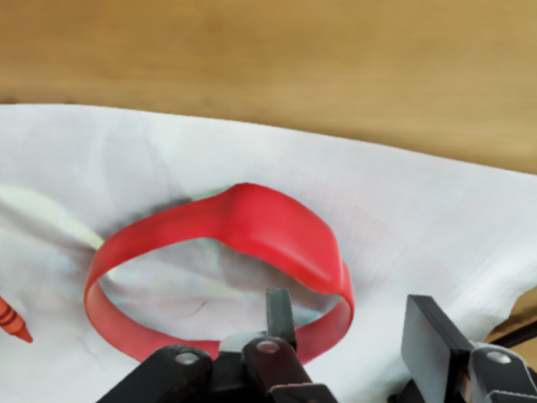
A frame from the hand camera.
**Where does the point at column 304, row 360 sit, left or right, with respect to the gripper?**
The point at column 304, row 360? left.

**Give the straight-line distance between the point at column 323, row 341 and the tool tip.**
My estimate: 0.022 m.

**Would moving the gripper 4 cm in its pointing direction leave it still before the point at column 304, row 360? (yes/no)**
no

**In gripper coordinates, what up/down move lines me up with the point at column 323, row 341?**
Move the gripper 0.015 m down.

